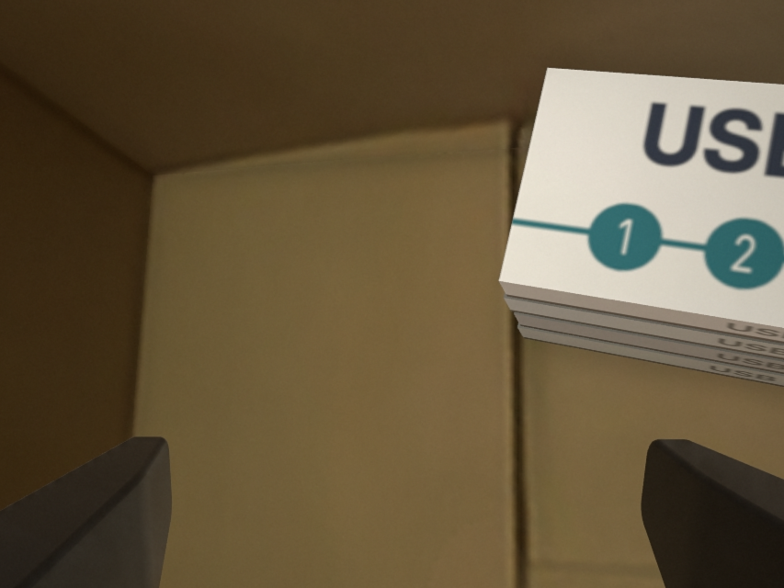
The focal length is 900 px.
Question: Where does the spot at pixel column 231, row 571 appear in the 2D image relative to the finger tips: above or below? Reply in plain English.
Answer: In the 2D image, the spot at pixel column 231, row 571 is below the finger tips.

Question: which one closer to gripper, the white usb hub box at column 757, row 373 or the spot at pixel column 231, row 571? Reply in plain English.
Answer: That's the white usb hub box at column 757, row 373.

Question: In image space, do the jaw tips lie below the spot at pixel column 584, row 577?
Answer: No.

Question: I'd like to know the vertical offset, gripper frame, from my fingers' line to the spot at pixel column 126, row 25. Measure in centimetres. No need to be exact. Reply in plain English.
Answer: It's 5 cm up.

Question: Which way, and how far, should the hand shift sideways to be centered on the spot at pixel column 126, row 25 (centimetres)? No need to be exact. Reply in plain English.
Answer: 7 cm left.

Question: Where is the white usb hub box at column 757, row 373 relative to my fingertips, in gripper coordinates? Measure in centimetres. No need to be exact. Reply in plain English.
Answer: Go 13 cm right, 5 cm down and 17 cm forward.

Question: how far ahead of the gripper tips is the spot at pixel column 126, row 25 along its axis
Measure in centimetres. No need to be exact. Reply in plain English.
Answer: The spot at pixel column 126, row 25 is 20 cm ahead.

